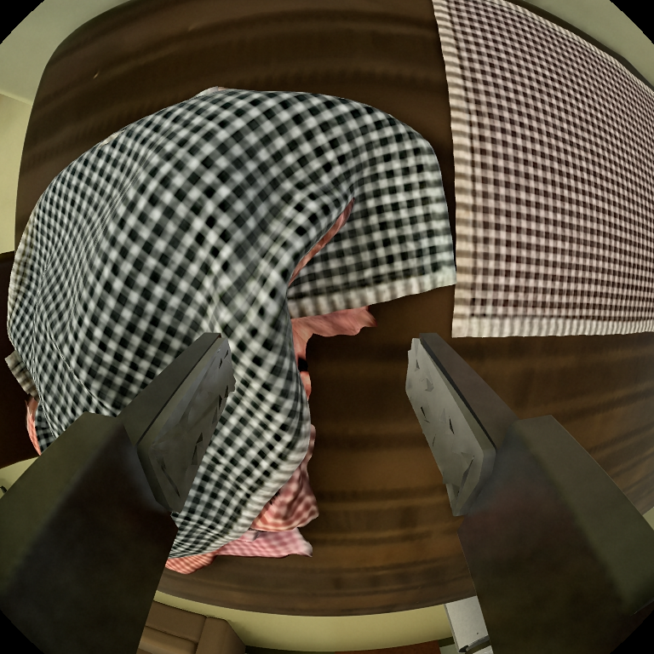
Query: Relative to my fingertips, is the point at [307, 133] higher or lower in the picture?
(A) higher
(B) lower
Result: A
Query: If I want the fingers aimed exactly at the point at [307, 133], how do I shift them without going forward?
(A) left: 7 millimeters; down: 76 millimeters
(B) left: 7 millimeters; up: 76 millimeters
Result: B
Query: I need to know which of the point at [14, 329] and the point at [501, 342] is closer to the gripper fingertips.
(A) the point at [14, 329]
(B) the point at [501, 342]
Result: B
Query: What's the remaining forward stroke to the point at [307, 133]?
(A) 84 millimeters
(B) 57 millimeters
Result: A
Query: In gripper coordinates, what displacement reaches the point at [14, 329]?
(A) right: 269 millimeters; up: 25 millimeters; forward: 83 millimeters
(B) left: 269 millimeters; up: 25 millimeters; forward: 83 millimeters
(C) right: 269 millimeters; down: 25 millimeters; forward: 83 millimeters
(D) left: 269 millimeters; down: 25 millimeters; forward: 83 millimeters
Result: D
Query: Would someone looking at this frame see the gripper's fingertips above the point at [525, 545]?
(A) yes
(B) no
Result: A
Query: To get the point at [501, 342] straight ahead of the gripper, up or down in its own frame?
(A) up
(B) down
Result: B
